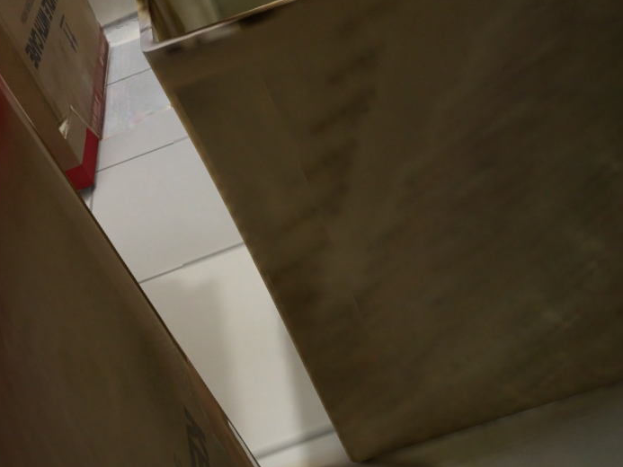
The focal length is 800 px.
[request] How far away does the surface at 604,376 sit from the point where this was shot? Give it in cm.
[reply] 61.3
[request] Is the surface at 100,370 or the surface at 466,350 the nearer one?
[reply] surface at 100,370
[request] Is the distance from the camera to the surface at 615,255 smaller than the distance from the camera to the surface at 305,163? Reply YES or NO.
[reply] NO
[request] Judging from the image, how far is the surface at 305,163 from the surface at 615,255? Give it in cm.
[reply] 22.9
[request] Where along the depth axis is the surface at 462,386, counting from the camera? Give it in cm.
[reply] 60.0
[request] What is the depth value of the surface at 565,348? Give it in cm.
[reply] 58.8
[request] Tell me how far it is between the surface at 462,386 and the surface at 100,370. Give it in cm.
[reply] 32.7
